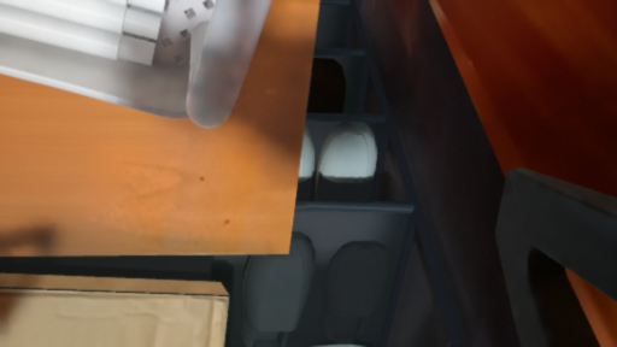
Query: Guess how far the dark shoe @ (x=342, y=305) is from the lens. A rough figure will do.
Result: The dark shoe @ (x=342, y=305) is at a depth of 75 cm.
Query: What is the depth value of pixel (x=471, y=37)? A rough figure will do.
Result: The depth of pixel (x=471, y=37) is 38 cm.
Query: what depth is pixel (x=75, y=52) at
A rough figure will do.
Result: In camera coordinates, pixel (x=75, y=52) has a depth of 35 cm.
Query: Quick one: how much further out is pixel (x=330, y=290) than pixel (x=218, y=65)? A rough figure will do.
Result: The range offset of pixel (x=330, y=290) beyond pixel (x=218, y=65) is 49 cm.
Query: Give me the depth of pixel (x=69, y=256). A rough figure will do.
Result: Relative to the camera, pixel (x=69, y=256) sits at a depth of 64 cm.
